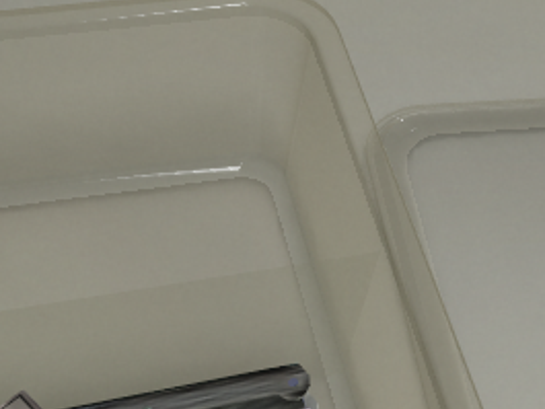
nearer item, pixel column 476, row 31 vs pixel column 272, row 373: Pixel column 272, row 373
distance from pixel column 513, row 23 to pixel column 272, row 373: 21.0 centimetres
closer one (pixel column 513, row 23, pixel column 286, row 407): Pixel column 286, row 407
